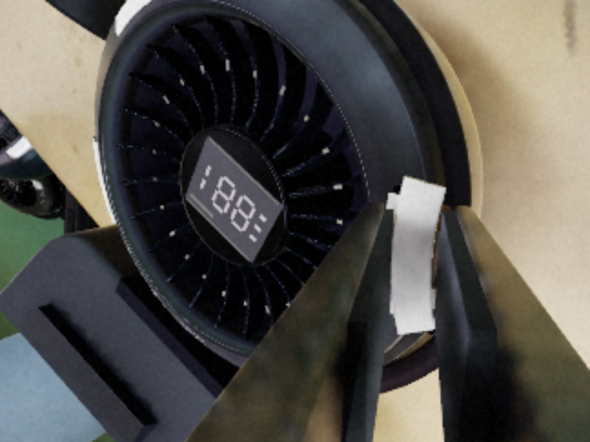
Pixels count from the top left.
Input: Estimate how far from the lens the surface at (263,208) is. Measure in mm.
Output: 150 mm
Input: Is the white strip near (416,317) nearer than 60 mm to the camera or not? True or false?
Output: false
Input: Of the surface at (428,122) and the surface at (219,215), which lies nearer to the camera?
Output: the surface at (428,122)
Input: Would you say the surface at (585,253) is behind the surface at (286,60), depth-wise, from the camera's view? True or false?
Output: true
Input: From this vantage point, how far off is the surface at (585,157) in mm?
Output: 141 mm
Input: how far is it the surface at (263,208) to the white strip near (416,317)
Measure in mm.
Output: 79 mm
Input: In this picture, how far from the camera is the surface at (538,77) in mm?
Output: 148 mm
